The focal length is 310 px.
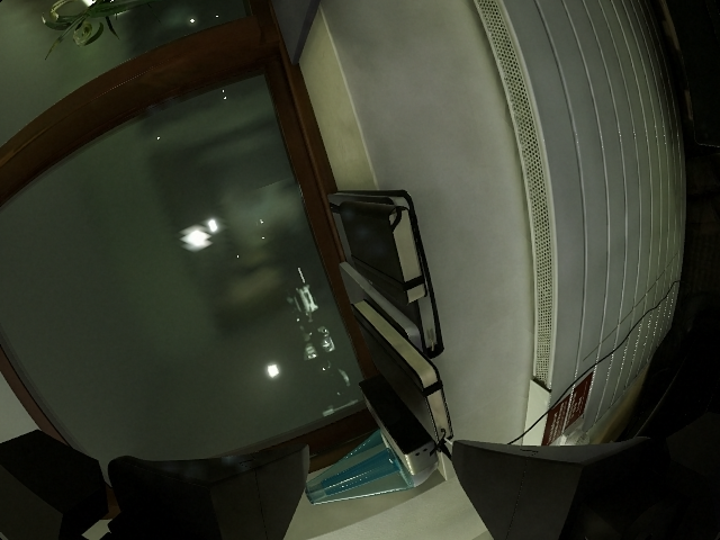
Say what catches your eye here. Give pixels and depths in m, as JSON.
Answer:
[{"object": "dark grey book", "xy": [302, 16], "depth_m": 0.226}, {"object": "humidifier", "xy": [369, 461], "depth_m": 0.415}, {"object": "black book", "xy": [420, 383], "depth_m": 0.199}, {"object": "black notebook", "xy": [383, 262], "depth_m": 0.220}]

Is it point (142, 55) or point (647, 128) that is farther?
point (647, 128)

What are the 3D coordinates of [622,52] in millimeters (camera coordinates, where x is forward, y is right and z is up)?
(291, 444, 368)

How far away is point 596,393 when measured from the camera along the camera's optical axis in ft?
1.552

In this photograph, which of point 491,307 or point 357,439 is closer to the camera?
point 491,307

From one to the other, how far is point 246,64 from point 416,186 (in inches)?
12.51

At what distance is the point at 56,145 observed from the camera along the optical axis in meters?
0.269

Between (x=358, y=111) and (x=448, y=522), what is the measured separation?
0.776 m

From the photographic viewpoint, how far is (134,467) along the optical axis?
0.042 m

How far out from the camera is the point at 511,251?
34.6 centimetres

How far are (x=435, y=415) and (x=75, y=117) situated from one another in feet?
1.730

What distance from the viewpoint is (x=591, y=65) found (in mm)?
269

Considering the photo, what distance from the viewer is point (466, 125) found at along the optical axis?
28.6cm

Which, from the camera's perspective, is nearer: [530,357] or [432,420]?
[432,420]

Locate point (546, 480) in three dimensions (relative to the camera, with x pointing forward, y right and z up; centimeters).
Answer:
(5.2, 4.4, -5.0)

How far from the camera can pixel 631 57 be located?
0.303 meters

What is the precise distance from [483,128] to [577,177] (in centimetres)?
13.3

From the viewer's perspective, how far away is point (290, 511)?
0.078 m
